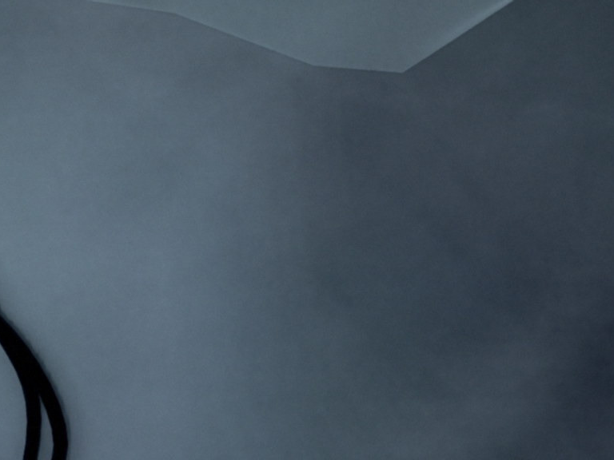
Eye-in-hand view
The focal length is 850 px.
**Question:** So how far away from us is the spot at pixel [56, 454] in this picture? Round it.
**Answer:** ~6in

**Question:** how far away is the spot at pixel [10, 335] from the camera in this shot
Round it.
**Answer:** ~6in

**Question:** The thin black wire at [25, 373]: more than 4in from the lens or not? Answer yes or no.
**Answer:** yes

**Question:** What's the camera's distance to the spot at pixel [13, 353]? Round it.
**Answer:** ~6in

